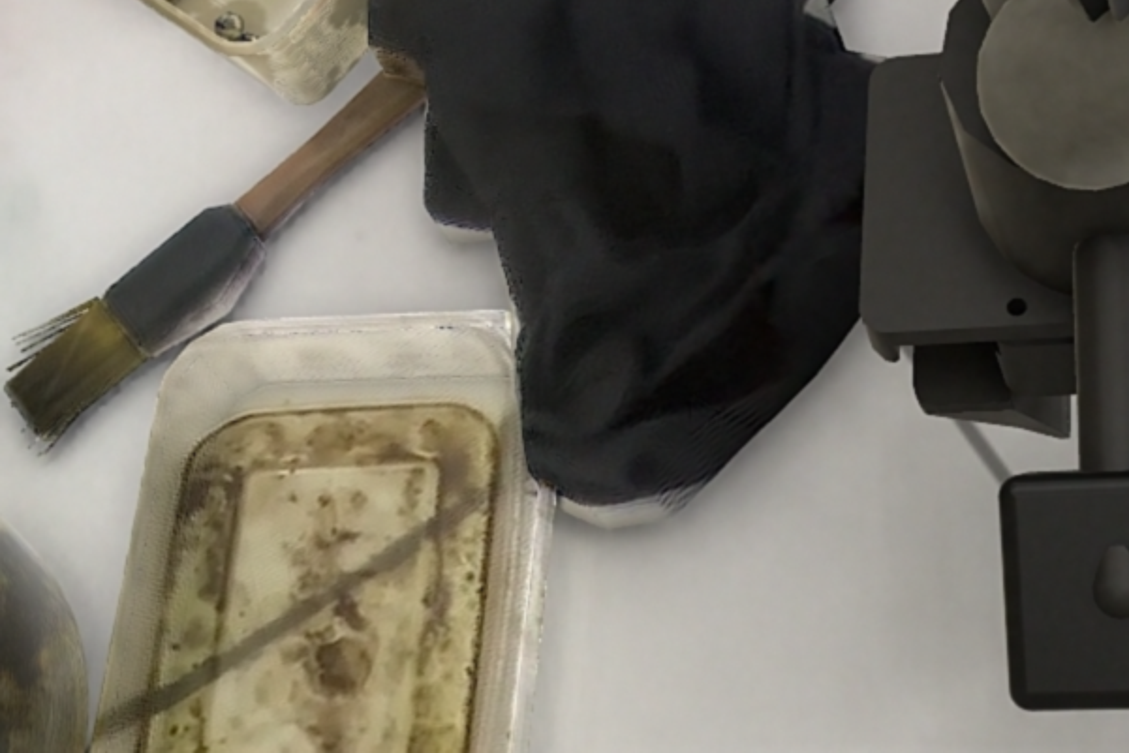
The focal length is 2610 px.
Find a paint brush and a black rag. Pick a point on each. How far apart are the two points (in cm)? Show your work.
Paint brush: pixel (218, 258), depth ~ 78.9 cm
Black rag: pixel (628, 162), depth ~ 75.1 cm
Difference across the image ~ 12.8 cm
Depth difference = 78.9 - 75.1 = 3.8 cm
Distance = sqrt(difference across the image**2 + depth difference**2) = sqrt(12.8**2 + 3.8**2) = 13.4 cm
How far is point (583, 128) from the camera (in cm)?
75.9
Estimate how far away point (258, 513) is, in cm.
75.6
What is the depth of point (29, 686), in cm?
69.7
